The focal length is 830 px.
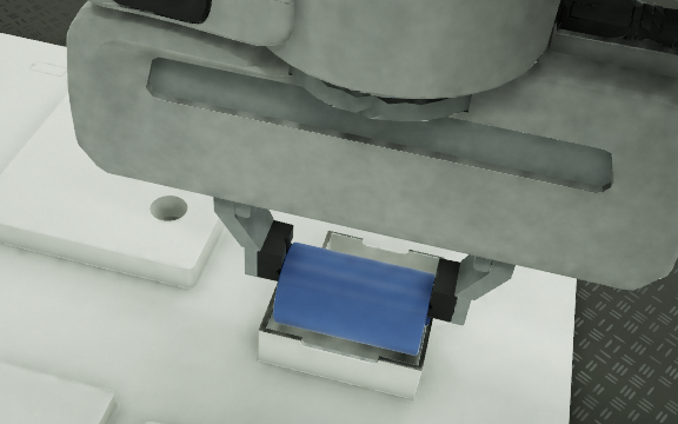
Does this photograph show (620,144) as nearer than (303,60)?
No

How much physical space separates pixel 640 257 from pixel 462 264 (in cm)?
7.2

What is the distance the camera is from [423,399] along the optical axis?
33.3cm

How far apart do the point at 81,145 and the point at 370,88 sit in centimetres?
12.0

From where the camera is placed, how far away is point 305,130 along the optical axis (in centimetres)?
25.6

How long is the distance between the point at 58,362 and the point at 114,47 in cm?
14.6

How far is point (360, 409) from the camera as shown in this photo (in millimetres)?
328

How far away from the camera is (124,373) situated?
330 millimetres

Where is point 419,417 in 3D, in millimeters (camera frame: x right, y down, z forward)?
(32, 81, 327)

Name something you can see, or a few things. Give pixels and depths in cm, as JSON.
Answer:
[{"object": "large blue cylinder", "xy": [319, 289], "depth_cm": 31.4}]

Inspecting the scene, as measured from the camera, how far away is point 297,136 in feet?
0.848

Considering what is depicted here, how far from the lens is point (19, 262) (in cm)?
36.8

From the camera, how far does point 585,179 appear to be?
0.809 ft

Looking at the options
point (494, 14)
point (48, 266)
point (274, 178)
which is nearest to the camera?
point (494, 14)

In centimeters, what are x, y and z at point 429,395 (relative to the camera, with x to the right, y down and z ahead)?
(3.6, 7.4, 33.5)

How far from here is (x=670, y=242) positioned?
0.251 m

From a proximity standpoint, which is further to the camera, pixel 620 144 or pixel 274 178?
pixel 274 178
